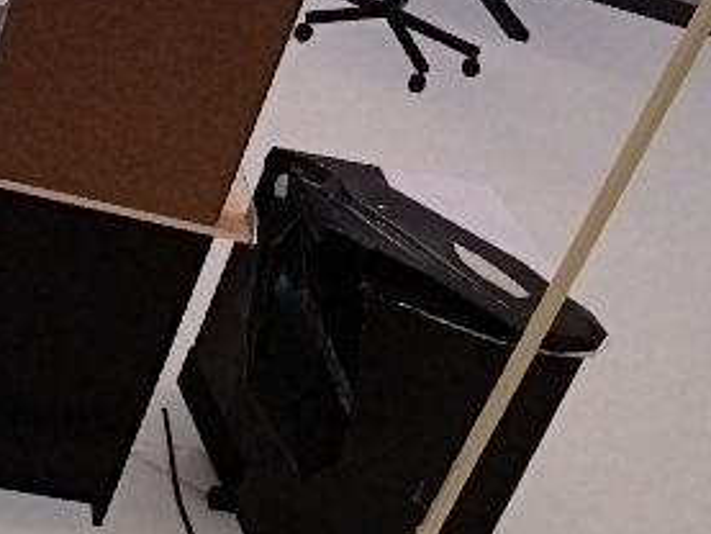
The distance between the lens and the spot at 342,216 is 208 cm.
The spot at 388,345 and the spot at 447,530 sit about 38 cm from each other.
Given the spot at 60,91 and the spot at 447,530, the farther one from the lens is the spot at 447,530.
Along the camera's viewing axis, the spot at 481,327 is 208 cm out.
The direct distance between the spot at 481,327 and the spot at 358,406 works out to 23 cm.
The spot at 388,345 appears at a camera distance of 214 cm.
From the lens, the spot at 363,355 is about 215 cm away.
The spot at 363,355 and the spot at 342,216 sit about 21 cm from each other.
